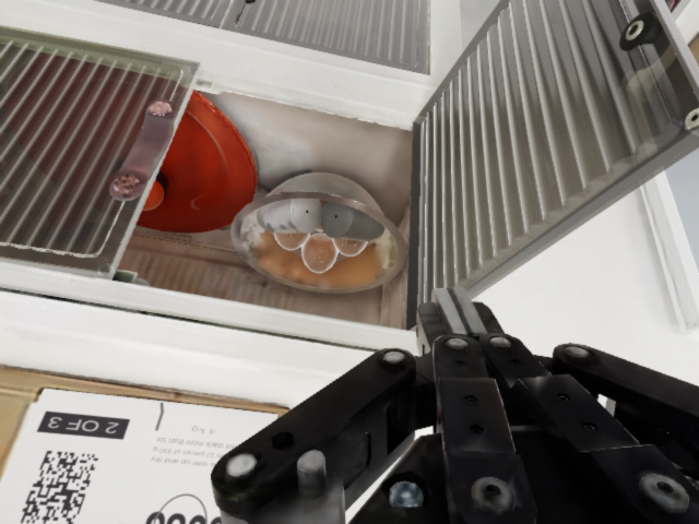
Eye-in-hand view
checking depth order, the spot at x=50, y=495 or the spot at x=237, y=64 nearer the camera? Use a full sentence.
In this photo, of the spot at x=50, y=495 and the spot at x=237, y=64, the one closer to the camera is the spot at x=50, y=495.
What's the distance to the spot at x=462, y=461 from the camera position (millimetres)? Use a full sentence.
The camera's distance to the spot at x=462, y=461 comes out to 77mm.
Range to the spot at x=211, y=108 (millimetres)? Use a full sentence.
Seen from the camera, the spot at x=211, y=108 lies at a depth of 433mm.
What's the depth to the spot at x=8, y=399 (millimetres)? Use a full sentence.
From the lens, the spot at x=8, y=399 is about 304mm away.
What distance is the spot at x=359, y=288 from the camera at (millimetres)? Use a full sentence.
Relative to the camera, the spot at x=359, y=288 sits at a depth of 590mm.
